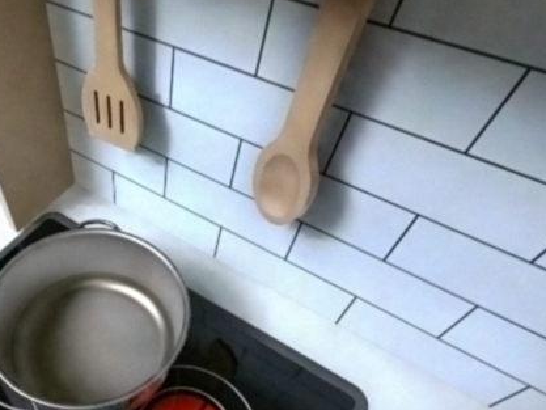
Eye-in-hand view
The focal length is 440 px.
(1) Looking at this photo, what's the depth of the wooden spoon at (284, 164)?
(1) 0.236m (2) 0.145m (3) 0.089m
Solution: 1
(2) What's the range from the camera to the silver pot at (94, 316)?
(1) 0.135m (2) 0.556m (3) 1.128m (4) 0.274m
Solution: 4
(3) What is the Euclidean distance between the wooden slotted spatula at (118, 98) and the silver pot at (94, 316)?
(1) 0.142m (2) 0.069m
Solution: 1
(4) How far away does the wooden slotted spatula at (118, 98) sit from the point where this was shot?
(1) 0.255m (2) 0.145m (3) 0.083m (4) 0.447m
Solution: 1
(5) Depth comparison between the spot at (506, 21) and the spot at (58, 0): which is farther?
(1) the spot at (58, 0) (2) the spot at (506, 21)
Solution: 1
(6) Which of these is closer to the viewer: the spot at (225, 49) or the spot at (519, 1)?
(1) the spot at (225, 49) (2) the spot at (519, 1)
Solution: 2
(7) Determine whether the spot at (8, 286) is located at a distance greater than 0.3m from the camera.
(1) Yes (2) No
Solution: 2
